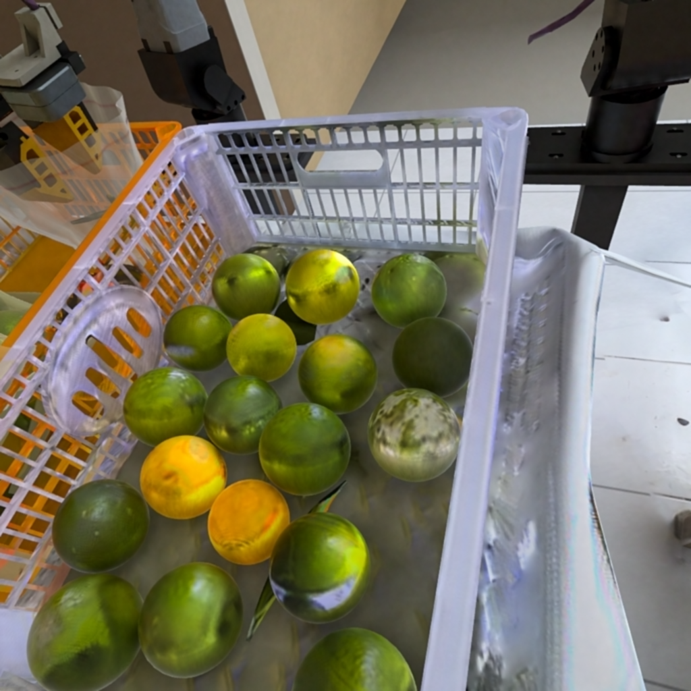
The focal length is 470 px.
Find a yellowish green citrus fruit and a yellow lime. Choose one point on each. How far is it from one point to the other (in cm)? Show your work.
Yellowish green citrus fruit: at (333, 379), depth ~ 32.3 cm
Yellow lime: at (312, 295), depth ~ 37.5 cm
Offset in the image plane ~ 6.6 cm
Depth offset = 37.5 - 32.3 = 5.2 cm
Distance = sqrt(offset in the image plane**2 + depth offset**2) = sqrt(6.6**2 + 5.2**2) = 8.4 cm
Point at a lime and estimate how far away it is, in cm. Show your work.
Pixel: (301, 467)
Opposite edges: (305, 403), (305, 495)
Span in the image = 495 - 403 = 92 px
Actual span ~ 5.9 cm
Distance = focal length * actual span / span in the image = 470 * 5.9 / 92 = 30.1 cm
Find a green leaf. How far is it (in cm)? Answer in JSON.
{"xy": [261, 609], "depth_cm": 29.6}
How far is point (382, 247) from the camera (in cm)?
45.9
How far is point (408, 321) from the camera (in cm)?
36.6
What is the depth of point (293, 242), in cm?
49.5
